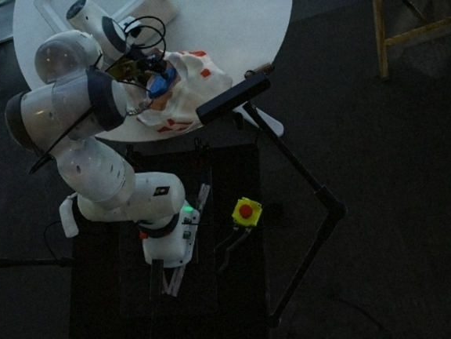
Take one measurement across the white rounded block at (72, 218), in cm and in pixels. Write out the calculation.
Physical size ≈ 11.0 cm
Edges: (66, 197), (77, 234)
Size in pixels = √((77 − 66)² + (234 − 197)²) = 39 px
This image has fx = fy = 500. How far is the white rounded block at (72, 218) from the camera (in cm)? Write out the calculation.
Distance from the camera = focal length × physical size ÷ size in pixels = 500 × 11.0 ÷ 39 = 141.0 cm
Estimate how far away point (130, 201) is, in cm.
113.9
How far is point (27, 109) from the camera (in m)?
0.88
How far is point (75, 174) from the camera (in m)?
0.91
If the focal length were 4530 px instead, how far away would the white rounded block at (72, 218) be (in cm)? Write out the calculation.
Distance from the camera = focal length × physical size ÷ size in pixels = 4530 × 11.0 ÷ 39 = 1277.7 cm
